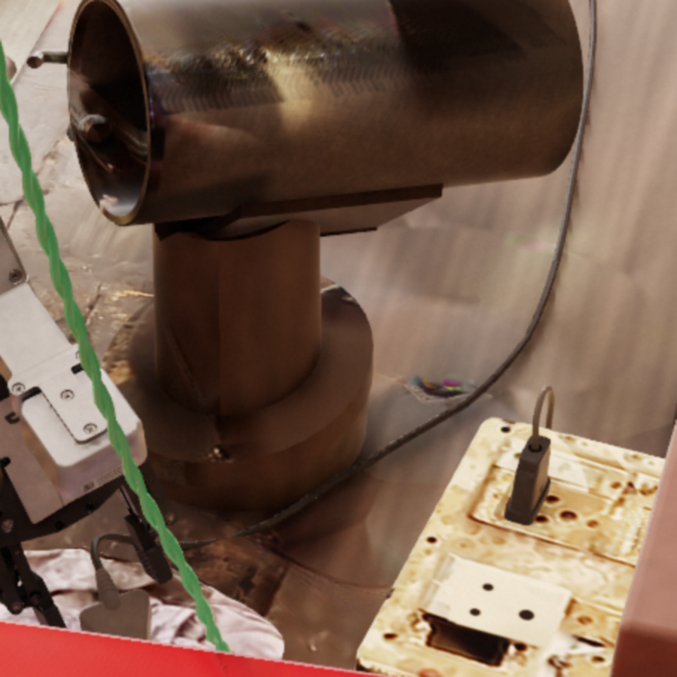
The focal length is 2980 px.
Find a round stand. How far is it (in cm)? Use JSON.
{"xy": [237, 350], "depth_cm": 149.5}
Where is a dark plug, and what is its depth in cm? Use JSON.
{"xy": [530, 467], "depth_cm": 140.6}
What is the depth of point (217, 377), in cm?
150.7
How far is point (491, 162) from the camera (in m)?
1.459
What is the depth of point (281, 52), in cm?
139.7
